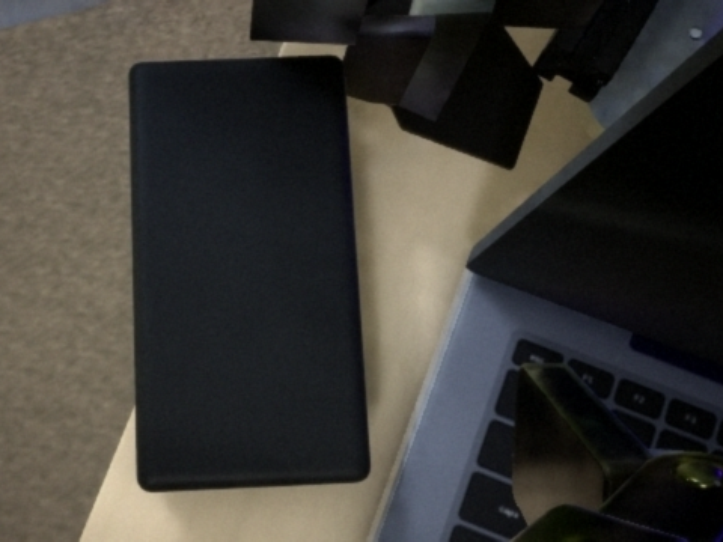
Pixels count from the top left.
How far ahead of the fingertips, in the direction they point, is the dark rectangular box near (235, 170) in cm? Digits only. 17
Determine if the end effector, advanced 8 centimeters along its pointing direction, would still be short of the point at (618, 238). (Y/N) Y
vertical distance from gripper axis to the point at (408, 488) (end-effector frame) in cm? down by 9
